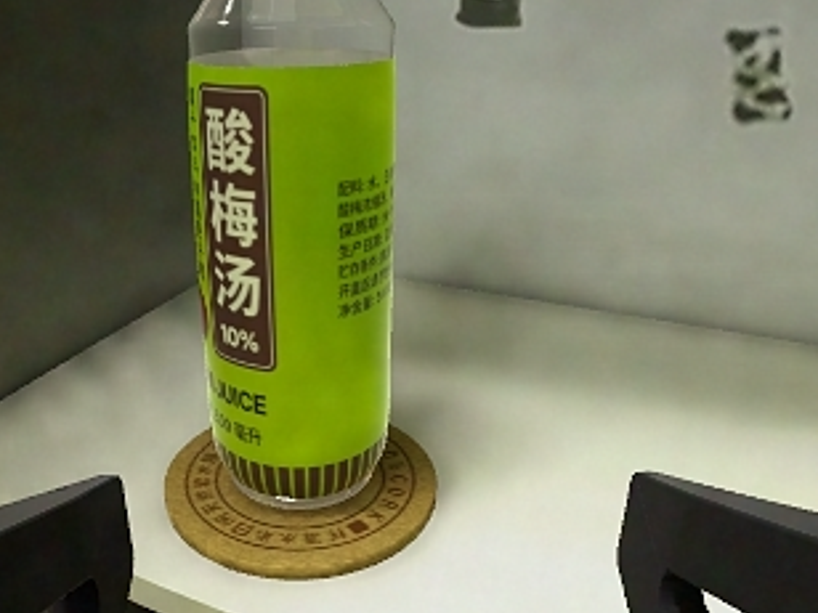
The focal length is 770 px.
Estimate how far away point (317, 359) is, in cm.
22.7
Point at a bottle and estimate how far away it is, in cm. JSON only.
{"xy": [282, 155], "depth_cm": 20.4}
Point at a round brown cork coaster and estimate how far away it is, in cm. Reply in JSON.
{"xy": [253, 547], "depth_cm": 23.5}
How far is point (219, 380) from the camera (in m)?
0.241
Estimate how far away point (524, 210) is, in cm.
43.4
